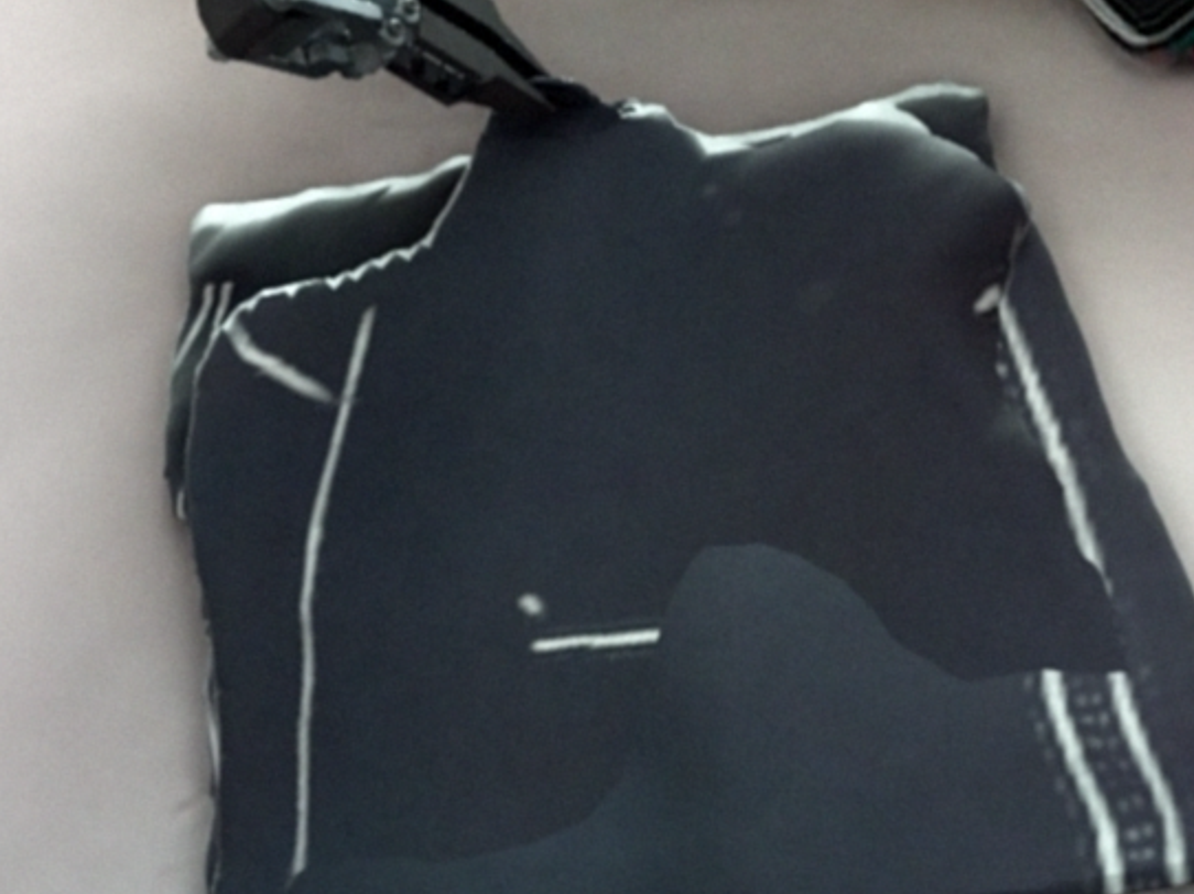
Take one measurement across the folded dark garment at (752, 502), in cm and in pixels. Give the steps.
Physical size ≈ 27.9 cm
Edges: (198, 593), (1121, 442)
Size in the image = √((1121 - 198)² + (593 - 442)²) = 935 px
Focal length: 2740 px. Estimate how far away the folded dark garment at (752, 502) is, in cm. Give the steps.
Distance = focal length · physical size / size in the image = 2740 · 27.9 / 935 = 81.8 cm
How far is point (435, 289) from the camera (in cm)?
87.3
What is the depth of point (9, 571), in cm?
85.2
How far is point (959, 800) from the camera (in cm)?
74.6
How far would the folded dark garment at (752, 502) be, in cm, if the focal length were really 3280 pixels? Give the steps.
Distance = focal length · physical size / size in the image = 3280 · 27.9 / 935 = 97.9 cm
